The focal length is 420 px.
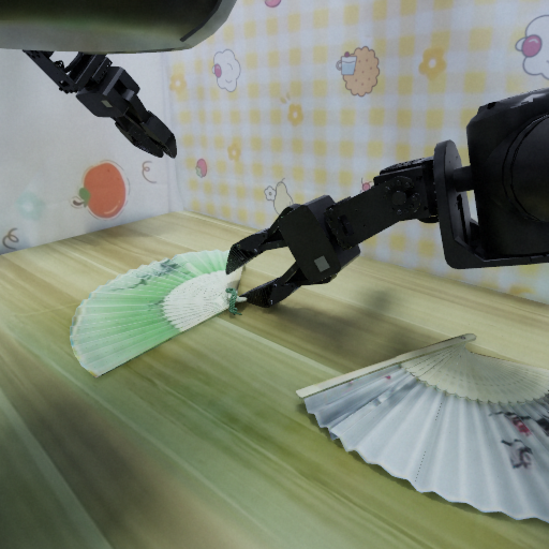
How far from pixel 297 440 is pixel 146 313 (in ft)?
0.845

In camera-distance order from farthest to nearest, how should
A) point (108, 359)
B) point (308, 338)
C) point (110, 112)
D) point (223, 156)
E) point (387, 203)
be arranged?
1. point (223, 156)
2. point (110, 112)
3. point (308, 338)
4. point (108, 359)
5. point (387, 203)

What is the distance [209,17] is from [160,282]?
435mm

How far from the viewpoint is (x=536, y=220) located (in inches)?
12.04

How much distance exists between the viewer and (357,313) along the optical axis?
1.717 feet

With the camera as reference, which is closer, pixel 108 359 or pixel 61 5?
pixel 61 5

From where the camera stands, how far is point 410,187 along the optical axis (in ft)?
1.145

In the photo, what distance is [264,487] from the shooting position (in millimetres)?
295

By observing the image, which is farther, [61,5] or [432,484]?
[432,484]

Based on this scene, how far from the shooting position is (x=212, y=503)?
28.3 centimetres

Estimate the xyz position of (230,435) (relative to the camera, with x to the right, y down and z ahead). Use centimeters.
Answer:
(-3.6, 12.9, 33.8)

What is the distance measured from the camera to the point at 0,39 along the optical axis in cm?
21.3

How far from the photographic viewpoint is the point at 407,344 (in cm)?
46.2

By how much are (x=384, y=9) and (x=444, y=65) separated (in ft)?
0.388

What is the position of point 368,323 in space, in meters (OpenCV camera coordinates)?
(0.112, 0.058, 0.502)

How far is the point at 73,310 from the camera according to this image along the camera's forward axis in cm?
51.9

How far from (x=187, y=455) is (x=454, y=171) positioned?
317 millimetres

